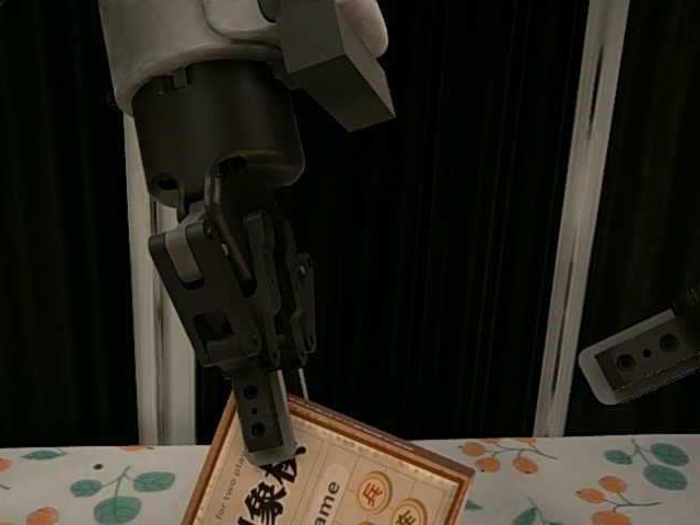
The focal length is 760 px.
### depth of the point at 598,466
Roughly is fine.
64 cm

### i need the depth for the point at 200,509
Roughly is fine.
33 cm

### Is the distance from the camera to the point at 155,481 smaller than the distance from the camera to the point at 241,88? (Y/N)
N

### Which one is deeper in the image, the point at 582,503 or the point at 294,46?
the point at 582,503

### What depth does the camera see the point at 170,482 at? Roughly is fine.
58 cm

